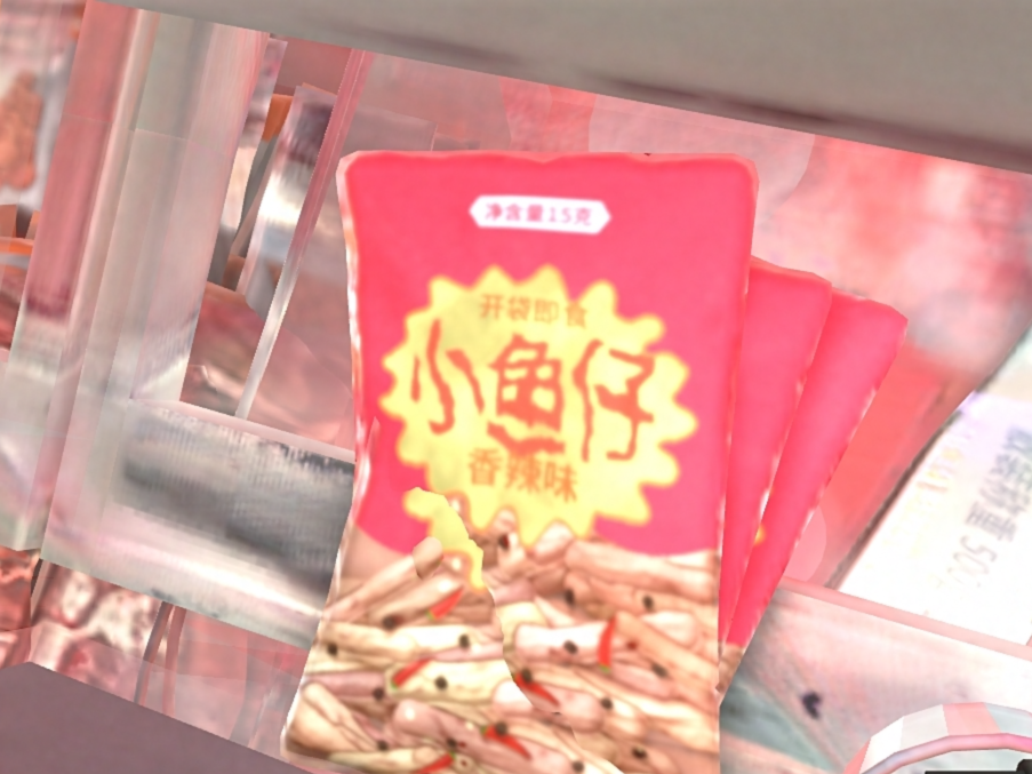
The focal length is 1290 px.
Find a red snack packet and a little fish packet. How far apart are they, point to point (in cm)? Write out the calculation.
Red snack packet: at (437, 736), depth ≈ 24.3 cm
Little fish packet: at (613, 334), depth ≈ 22.6 cm
Difference across the image ≈ 8.1 cm
Depth difference = 24.3 − 22.6 = 1.7 cm
Straight-line distance = √(difference across the image² + depth difference²) = √(8.1² + 1.7²) = 8.3 cm
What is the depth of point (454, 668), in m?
0.24
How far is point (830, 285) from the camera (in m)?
0.22
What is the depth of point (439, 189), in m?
0.24
